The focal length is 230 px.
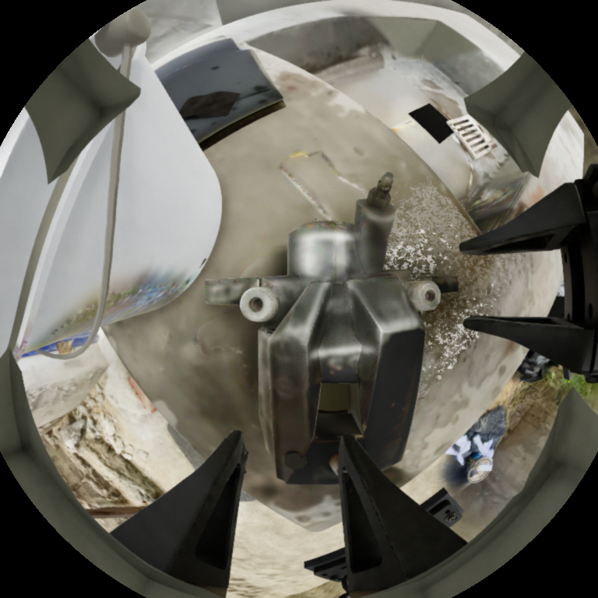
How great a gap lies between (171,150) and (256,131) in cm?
12.9

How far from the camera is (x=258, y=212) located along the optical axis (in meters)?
0.166

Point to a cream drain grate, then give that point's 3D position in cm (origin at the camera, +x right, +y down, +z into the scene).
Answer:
(471, 121), at (40.4, -41.5, 31.8)

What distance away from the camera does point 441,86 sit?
0.333 m

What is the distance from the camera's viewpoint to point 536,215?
0.059m

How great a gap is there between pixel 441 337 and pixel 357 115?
21.7 cm

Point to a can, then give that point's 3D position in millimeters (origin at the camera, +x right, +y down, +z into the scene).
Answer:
(483,471), at (1077, 1005, 762)

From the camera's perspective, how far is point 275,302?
0.108 meters

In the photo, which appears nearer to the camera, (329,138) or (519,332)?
(519,332)

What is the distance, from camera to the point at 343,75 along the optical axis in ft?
1.083

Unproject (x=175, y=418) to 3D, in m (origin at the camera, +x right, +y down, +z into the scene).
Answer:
(-0.108, 0.104, 0.163)

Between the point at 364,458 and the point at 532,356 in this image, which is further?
the point at 532,356

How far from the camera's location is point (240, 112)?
0.523 ft

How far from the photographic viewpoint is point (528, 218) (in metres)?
0.064

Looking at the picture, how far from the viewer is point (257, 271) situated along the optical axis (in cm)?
16.6

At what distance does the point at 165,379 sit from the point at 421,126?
1.886ft

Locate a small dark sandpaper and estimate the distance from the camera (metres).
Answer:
[205, 102], 0.155 metres

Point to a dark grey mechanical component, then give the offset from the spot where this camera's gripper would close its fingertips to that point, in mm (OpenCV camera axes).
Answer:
(314, 327), offset (10, -50, 12)

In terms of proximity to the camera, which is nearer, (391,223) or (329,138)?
(391,223)

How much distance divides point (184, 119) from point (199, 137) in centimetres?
4.2

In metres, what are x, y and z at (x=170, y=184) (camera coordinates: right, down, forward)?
(-0.056, -0.049, 0.081)
